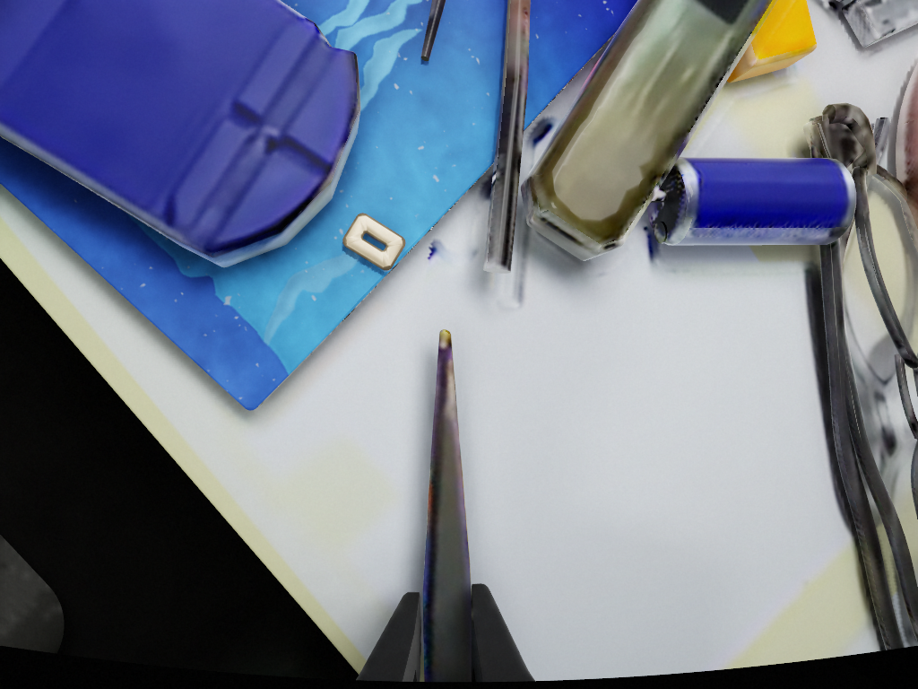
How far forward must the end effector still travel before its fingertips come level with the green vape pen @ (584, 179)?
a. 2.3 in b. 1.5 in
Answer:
b. 1.5 in
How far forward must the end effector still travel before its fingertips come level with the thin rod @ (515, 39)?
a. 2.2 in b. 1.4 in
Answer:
a. 2.2 in
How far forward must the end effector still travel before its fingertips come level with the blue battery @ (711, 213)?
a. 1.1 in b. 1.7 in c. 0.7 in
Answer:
b. 1.7 in
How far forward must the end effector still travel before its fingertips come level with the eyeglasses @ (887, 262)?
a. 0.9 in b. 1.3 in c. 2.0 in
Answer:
c. 2.0 in
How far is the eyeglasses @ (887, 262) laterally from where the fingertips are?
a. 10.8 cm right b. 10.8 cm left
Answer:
a. 10.8 cm right
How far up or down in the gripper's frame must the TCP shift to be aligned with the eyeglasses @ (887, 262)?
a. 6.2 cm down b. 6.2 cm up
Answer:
b. 6.2 cm up
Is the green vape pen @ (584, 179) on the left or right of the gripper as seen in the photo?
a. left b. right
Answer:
b. right
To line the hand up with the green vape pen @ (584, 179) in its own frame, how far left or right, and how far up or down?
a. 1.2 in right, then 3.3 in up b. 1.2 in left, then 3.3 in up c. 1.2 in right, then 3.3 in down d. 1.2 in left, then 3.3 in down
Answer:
a. 1.2 in right, then 3.3 in up
